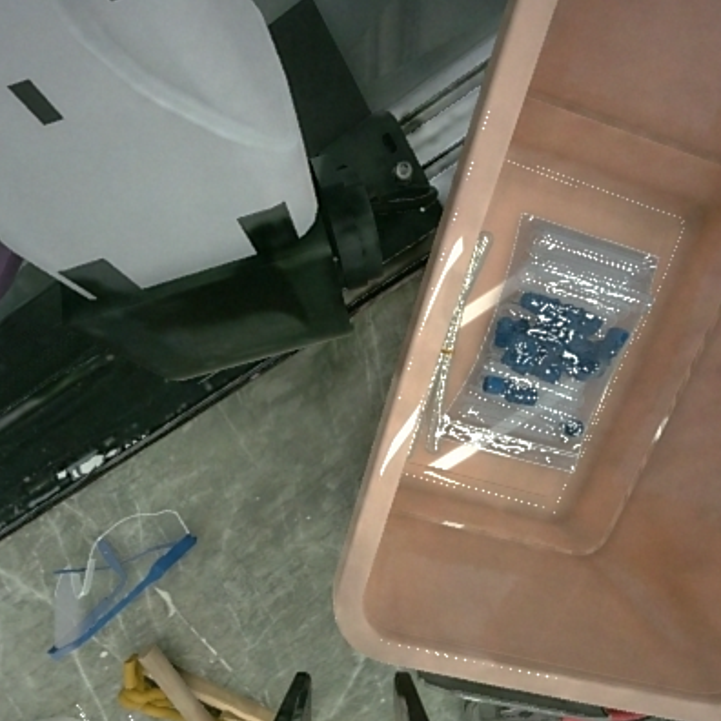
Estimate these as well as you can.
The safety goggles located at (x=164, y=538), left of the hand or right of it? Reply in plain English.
Should be left.
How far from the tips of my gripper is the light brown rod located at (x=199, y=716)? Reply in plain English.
The light brown rod located at (x=199, y=716) is 297 mm away.
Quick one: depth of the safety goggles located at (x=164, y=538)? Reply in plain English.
Close to 275 mm.
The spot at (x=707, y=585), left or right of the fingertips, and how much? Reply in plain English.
That's 191 mm right.
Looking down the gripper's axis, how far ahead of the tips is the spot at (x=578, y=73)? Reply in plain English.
The spot at (x=578, y=73) is 53 mm ahead.
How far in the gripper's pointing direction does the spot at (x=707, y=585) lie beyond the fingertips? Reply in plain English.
79 mm from the fingertips.
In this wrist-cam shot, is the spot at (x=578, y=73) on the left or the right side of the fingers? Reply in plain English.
Right, no doubt.
